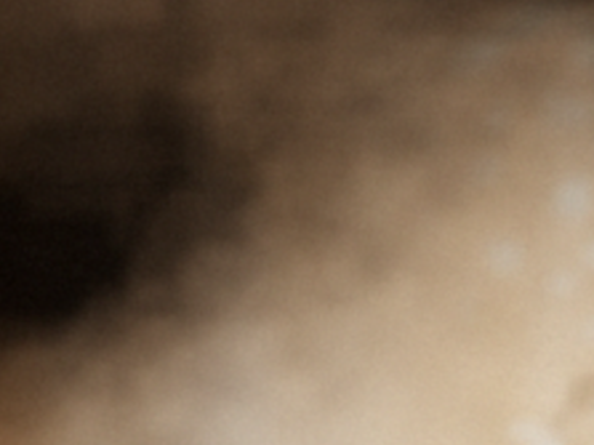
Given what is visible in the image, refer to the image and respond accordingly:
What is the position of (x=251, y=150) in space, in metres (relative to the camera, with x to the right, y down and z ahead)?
(-0.003, -0.005, 0.093)

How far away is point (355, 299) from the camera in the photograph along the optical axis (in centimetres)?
9.7

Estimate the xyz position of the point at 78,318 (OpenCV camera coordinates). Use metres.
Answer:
(-0.015, 0.007, 0.096)

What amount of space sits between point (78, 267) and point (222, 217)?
11 millimetres

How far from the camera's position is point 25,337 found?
0.096m

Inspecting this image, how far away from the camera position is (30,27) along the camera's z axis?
89 mm

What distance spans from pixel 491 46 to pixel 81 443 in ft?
0.134

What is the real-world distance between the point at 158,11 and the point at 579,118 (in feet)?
0.096

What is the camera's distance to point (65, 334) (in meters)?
0.096

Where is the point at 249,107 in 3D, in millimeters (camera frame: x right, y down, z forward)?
(-3, -8, 92)

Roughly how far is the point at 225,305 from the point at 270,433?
0.035 feet

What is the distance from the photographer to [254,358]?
0.321ft

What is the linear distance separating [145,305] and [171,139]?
1.2 centimetres

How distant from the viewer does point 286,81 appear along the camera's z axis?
91 mm

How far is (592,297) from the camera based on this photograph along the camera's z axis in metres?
0.098

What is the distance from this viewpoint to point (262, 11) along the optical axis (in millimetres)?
90

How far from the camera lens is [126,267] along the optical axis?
0.095m
